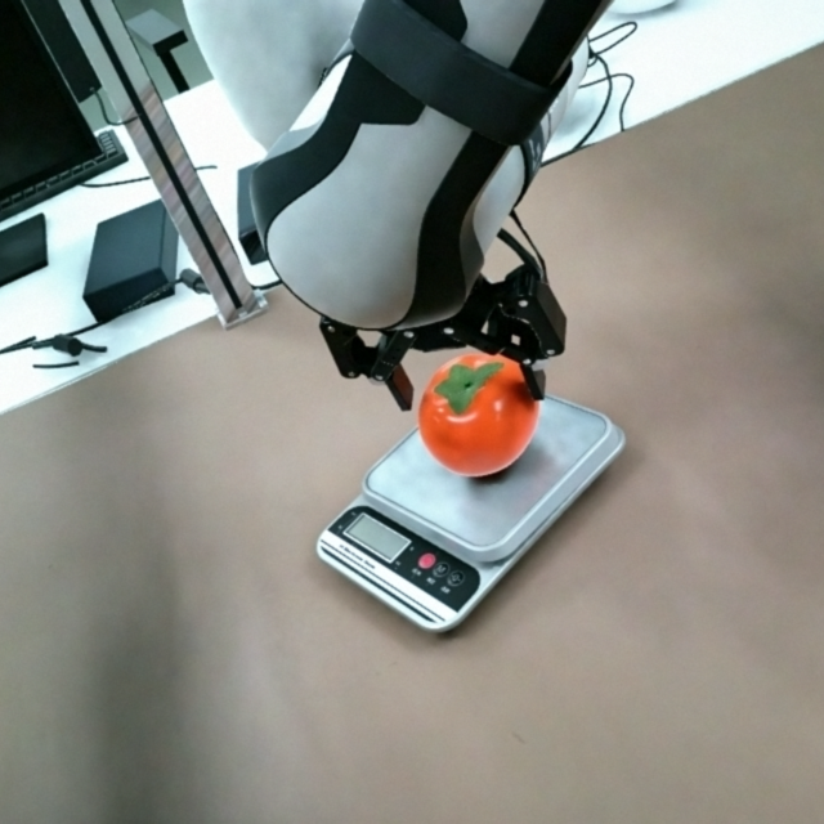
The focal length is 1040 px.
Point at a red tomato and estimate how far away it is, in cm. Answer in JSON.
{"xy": [465, 398], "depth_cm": 69.5}
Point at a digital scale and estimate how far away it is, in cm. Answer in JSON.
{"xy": [446, 532], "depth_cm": 70.4}
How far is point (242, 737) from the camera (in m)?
0.68
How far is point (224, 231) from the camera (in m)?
1.07
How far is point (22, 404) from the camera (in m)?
1.10
